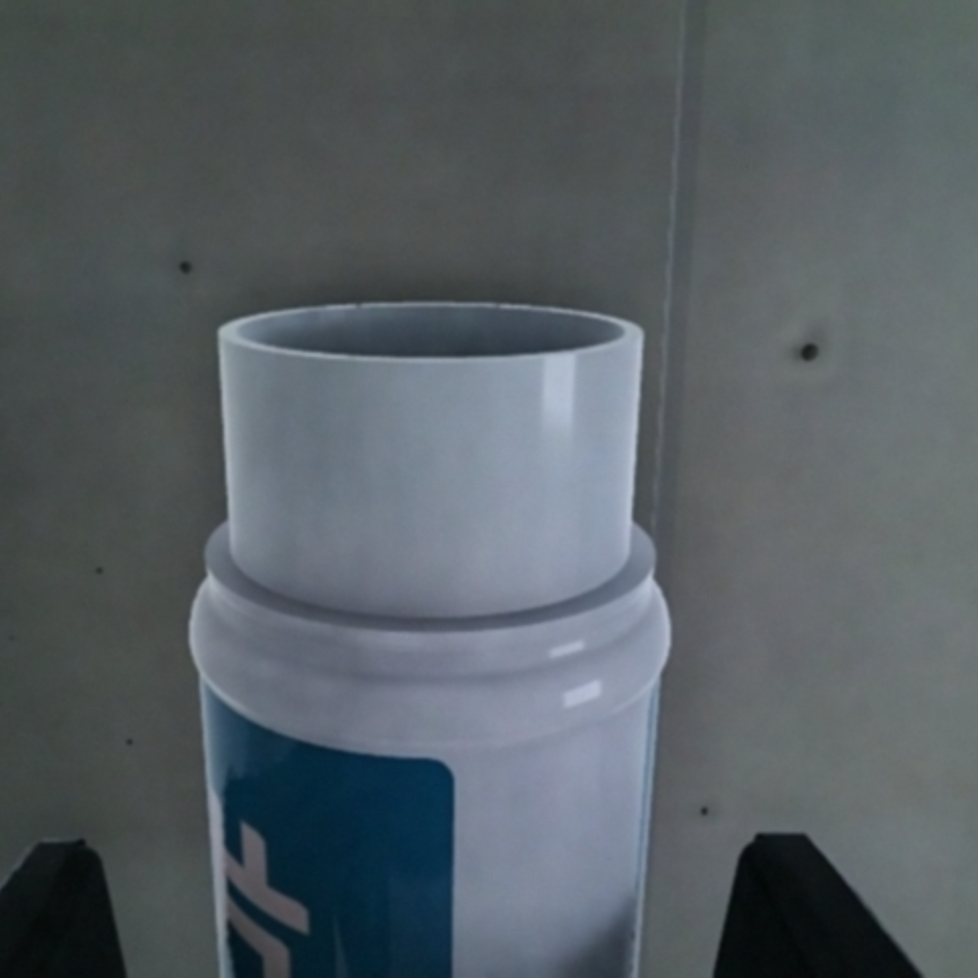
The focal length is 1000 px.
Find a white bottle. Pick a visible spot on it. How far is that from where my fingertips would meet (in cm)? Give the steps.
Where the fingertips would meet: at (418, 907), depth ~ 9.0 cm
White bottle: at (357, 587), depth ~ 6.5 cm
Forward = object depth - fingertip depth = 6.5 - 9.0 = -2.5 cm
Right of the fingertips ~ -0.4 cm
Down from the fingertips ~ -3.1 cm
Total distance = sqrt(forward**2 + right**2 + down**2) = sqrt((-2.5)**2 + (-0.4)**2 + (-3.1)**2) = 4.0 cm
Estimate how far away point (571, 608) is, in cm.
6.6
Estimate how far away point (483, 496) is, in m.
0.062
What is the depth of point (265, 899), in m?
0.072
